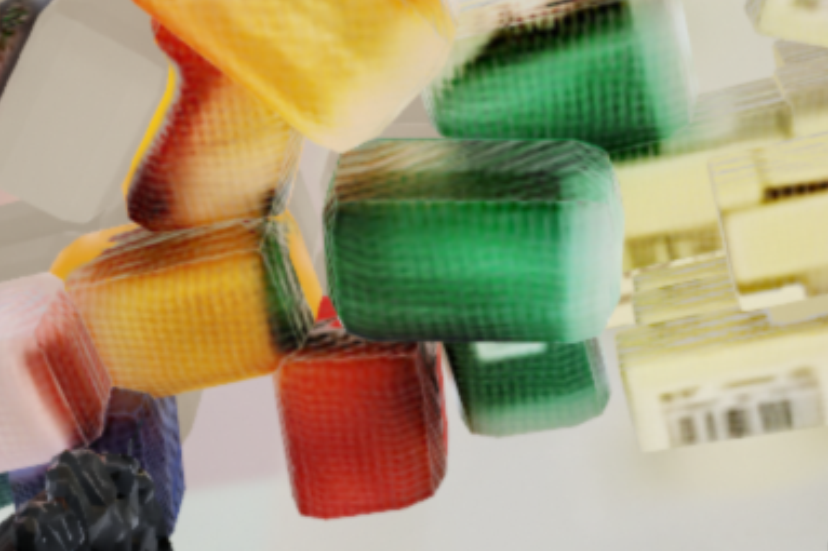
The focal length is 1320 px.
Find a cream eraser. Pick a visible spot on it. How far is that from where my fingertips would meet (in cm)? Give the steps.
Where the fingertips would meet: pixel (487, 513), depth ~ 9.8 cm
Cream eraser: pixel (666, 379), depth ~ 18.9 cm
Ahead = object depth - fingertip depth = 18.9 - 9.8 = 9.1 cm
Right of the fingertips ~ 2.9 cm
Down from the fingertips ~ 0.1 cm
Straight-line distance = sqrt(ahead**2 + right**2 + down**2) = sqrt(9.1**2 + 2.9**2 + 0.1**2) = 9.6 cm
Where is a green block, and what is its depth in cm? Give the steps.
Pixel: (535, 217)
Opposite edges: (324, 240), (622, 240)
Size in pixels = 622 - 324 = 298 px
True size ~ 3.6 cm
Depth = focal length * true size / size in pixels = 1320 * 3.6 / 298 = 15.9 cm
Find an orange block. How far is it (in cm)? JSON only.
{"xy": [349, 14], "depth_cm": 14.6}
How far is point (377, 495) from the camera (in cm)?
19.6
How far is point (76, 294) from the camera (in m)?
0.185
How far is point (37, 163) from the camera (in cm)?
18.0
